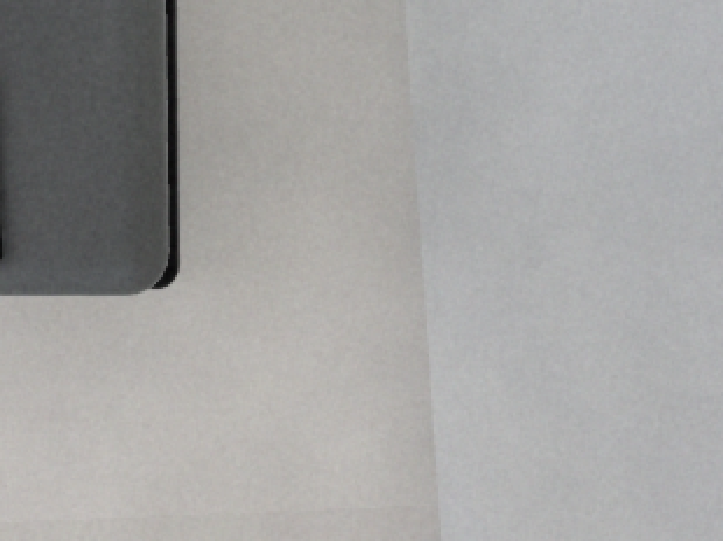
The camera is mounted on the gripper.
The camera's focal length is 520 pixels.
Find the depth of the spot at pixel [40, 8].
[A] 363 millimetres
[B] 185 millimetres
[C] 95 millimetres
[A]
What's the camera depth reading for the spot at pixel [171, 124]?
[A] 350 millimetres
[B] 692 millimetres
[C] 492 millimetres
[C]
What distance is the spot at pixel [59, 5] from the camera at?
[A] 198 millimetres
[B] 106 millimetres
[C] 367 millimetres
[C]
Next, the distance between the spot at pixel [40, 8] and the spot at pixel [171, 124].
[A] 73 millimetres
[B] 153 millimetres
[B]
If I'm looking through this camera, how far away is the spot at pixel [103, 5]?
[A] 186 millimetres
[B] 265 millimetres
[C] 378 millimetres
[C]
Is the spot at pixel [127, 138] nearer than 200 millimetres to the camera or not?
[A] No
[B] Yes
[A]
